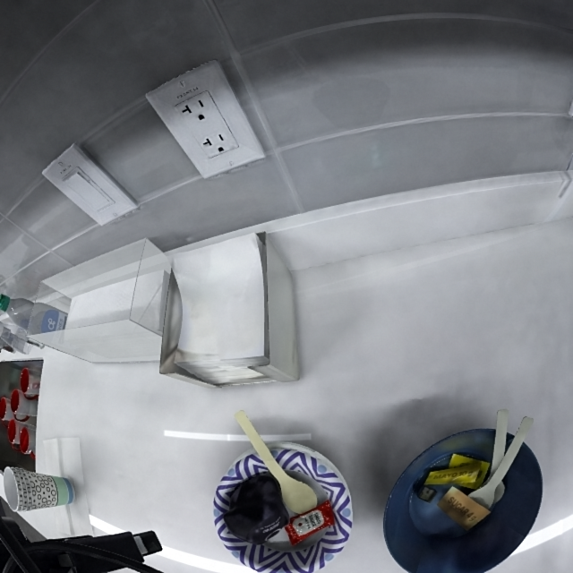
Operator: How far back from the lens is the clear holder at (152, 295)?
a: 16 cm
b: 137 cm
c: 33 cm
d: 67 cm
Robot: c
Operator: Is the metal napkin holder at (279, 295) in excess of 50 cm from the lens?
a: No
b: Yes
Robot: a
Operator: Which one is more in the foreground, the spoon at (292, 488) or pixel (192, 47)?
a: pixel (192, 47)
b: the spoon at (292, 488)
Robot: a
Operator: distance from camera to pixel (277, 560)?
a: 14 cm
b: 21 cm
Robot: b
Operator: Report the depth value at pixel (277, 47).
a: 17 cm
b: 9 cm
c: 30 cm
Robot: a
